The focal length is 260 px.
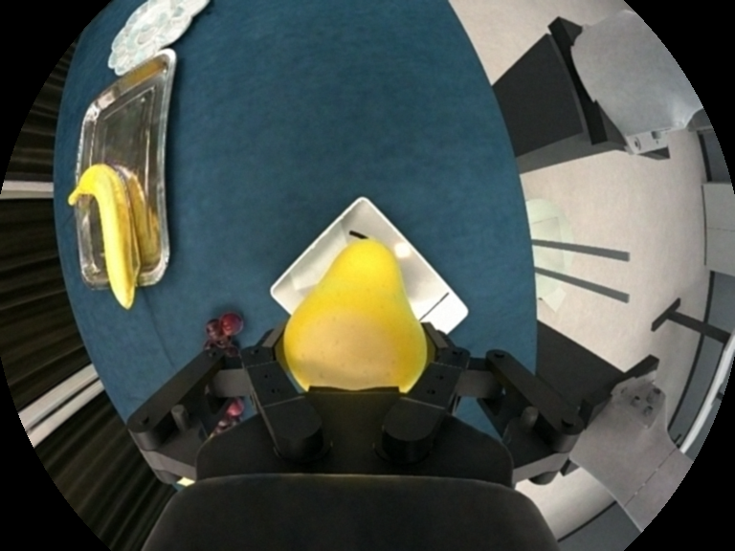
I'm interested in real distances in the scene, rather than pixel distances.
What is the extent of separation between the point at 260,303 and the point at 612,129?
0.404 meters

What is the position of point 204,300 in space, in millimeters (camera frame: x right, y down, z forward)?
(-151, 23, 207)

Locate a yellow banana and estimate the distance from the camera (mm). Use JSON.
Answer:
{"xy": [117, 219], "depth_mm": 159}

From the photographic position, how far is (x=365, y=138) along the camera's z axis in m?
0.186

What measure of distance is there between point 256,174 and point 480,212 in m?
0.189

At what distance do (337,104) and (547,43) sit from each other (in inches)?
11.14

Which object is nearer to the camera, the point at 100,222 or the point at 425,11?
the point at 425,11

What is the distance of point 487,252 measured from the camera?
0.205m

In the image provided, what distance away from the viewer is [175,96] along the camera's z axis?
167 mm

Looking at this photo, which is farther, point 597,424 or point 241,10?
point 597,424

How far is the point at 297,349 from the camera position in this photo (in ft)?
0.349

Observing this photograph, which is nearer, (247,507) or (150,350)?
(247,507)

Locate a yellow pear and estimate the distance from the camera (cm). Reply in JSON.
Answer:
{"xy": [350, 310], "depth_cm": 10.7}

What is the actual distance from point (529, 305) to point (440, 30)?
0.285 metres

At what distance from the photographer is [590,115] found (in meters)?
0.171

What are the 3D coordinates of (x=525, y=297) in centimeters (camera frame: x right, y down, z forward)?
(15.0, 2.1, 21.4)

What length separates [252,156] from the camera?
18.5cm

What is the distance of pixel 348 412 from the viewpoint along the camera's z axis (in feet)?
0.224

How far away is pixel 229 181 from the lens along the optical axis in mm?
188
